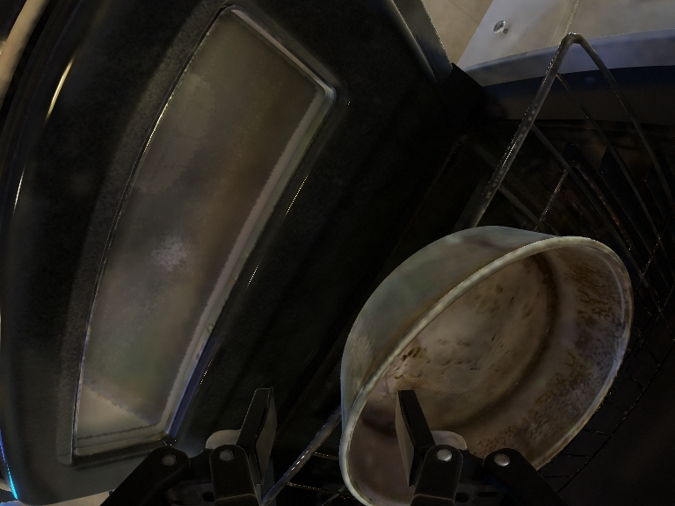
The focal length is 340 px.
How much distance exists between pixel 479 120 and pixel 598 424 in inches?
23.48

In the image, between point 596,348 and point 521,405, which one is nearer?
point 596,348

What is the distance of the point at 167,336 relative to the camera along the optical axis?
25.5 cm

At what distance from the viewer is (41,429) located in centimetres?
16.5

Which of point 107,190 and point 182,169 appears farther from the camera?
point 182,169

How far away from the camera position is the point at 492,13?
20.85 inches

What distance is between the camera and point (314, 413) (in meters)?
0.52

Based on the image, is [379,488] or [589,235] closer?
[379,488]

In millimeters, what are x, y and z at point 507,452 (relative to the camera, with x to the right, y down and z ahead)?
(54, 63, 86)

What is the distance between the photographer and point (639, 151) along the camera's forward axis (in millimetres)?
206

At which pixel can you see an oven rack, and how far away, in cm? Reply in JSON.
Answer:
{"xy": [577, 162], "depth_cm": 28.1}

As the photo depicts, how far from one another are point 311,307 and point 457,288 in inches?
11.31

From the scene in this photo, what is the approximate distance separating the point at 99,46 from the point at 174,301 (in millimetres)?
191

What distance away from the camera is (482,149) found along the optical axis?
434 mm

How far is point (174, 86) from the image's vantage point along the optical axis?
0.15 m

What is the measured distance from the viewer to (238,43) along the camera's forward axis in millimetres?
170

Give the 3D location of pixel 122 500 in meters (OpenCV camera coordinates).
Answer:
(-0.059, 0.068, 0.063)
